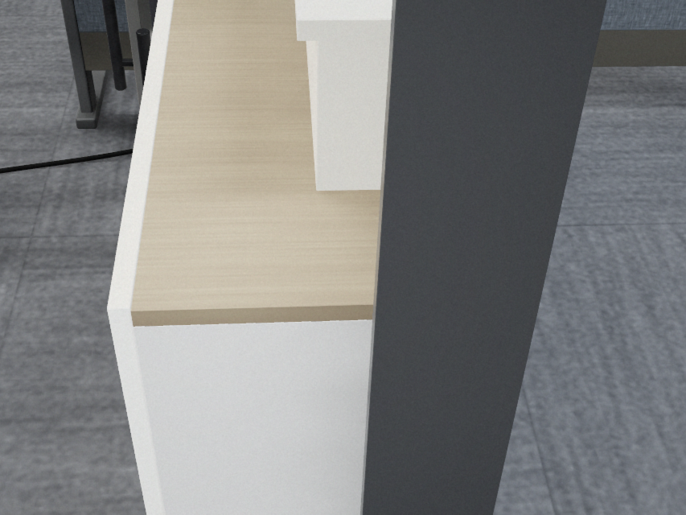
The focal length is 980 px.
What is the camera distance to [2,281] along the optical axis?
1.232 m

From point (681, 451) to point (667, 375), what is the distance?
4.36 inches

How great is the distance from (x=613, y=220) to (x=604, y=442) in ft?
1.294

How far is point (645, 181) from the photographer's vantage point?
4.661ft

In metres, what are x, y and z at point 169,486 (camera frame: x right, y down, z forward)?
(-0.110, 0.146, 0.625)

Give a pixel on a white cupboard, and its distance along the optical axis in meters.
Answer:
(125, 265), 0.545 meters

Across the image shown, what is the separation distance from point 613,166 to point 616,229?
14.7 cm

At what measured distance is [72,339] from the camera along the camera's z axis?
1161 mm

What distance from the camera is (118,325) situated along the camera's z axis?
0.529 meters

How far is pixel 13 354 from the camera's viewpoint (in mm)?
1142

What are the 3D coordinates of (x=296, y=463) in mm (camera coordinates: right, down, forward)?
(-29, 130, 618)

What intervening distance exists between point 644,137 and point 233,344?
1.123m

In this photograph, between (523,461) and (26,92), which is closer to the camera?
(523,461)

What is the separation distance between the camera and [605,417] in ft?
3.582

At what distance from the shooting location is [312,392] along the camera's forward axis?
57.3 centimetres

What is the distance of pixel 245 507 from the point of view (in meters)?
0.646

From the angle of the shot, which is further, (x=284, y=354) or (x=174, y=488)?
(x=174, y=488)

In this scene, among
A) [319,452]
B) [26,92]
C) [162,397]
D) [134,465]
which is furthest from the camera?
[26,92]
